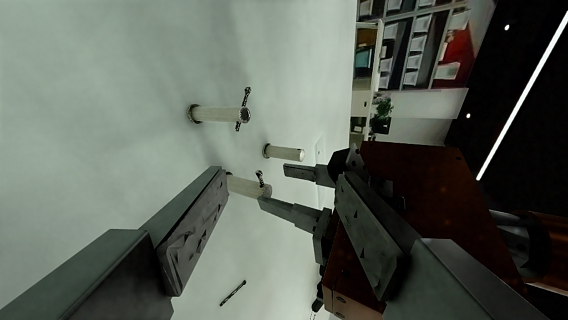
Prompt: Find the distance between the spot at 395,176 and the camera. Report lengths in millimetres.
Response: 142

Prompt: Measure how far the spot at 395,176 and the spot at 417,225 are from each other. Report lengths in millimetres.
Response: 45

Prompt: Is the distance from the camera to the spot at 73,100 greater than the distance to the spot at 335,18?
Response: No

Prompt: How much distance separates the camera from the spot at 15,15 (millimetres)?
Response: 82

